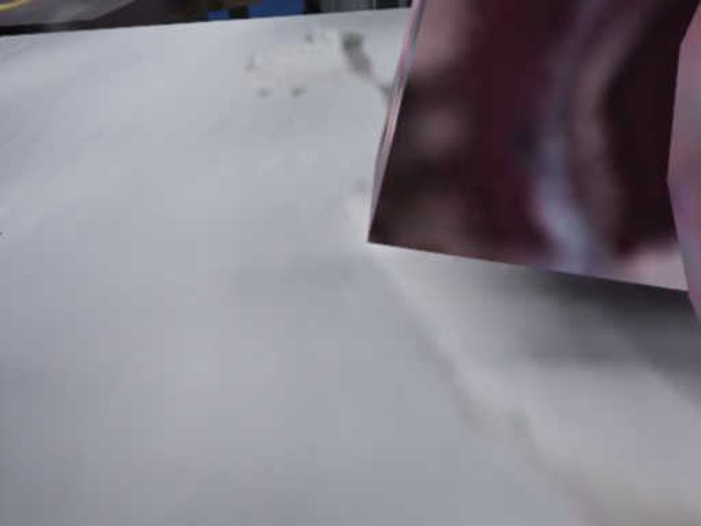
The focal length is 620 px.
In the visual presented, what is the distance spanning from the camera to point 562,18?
0.140m

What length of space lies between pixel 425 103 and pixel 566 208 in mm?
47

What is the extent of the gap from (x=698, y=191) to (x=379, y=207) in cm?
10.2

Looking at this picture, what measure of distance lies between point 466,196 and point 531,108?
0.090 ft

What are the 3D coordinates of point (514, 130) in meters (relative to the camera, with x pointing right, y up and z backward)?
(0.040, 0.033, -0.154)

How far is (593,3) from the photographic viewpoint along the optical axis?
0.452ft

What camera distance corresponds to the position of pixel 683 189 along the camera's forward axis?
0.075 m

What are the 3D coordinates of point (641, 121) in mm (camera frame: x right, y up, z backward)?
(70, 34, -151)

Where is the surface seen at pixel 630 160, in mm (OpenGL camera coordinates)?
(70, 25, -156)

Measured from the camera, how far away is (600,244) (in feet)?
0.554

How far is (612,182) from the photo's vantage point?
6.27 inches

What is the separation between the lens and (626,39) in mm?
141

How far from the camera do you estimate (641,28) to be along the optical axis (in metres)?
0.140

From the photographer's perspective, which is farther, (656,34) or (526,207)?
(526,207)

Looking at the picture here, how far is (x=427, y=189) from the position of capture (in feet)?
0.539

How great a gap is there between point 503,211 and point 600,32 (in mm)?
49

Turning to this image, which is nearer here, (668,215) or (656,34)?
(656,34)

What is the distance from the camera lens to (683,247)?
0.080 metres

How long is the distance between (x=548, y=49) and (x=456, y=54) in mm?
21

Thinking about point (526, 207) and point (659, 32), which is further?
point (526, 207)

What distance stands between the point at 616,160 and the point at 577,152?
10 millimetres
